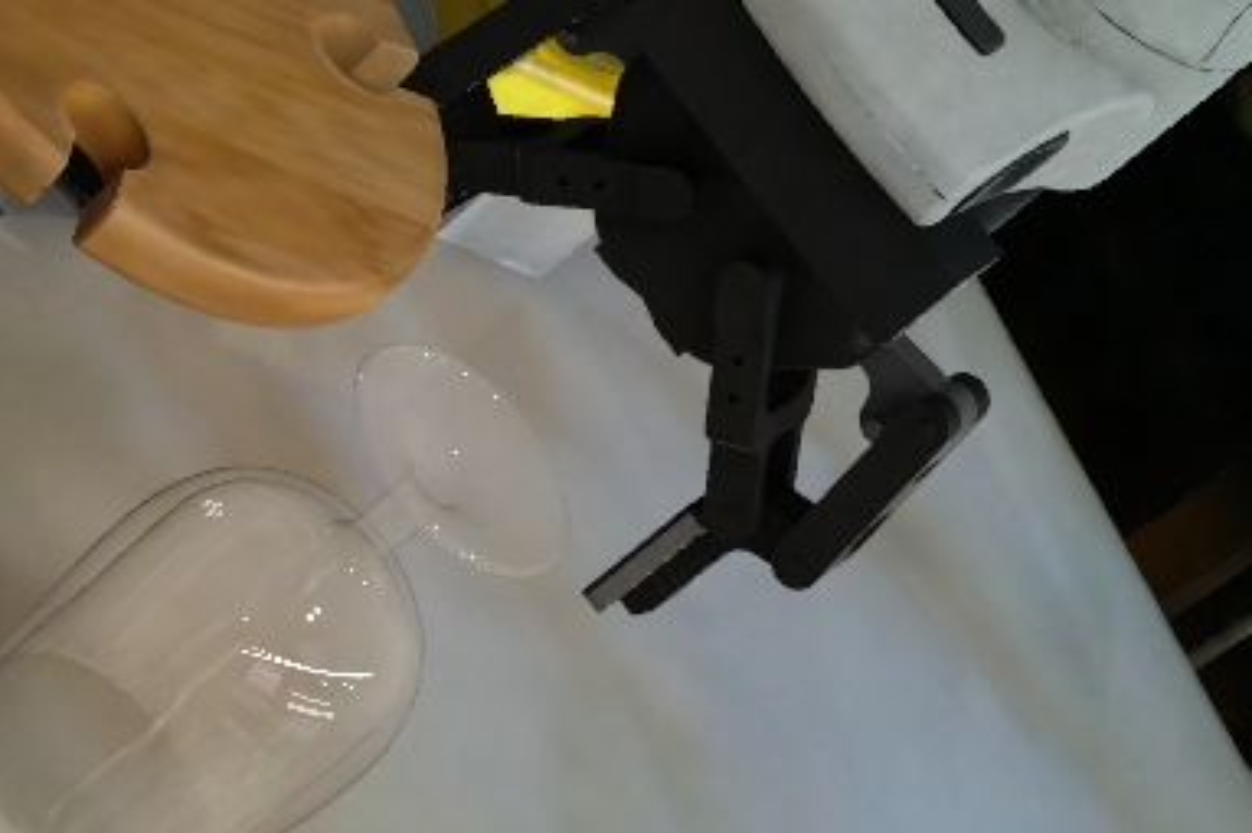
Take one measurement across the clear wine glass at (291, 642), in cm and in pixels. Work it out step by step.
Physical span ≈ 8.1 cm
Opposite edges: (147, 498), (391, 742)
Span in the image = sqrt((391 - 147)^2 + (742 - 498)^2) = 345 px
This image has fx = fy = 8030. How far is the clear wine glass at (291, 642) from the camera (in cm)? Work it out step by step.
Distance from the camera = focal length * physical span / span in the image = 8030 * 8.1 / 345 = 188.5 cm
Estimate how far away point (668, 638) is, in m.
2.125
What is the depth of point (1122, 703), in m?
2.257
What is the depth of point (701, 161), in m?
1.780
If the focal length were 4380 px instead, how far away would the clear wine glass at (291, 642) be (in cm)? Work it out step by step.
Distance from the camera = focal length * physical span / span in the image = 4380 * 8.1 / 345 = 102.8 cm
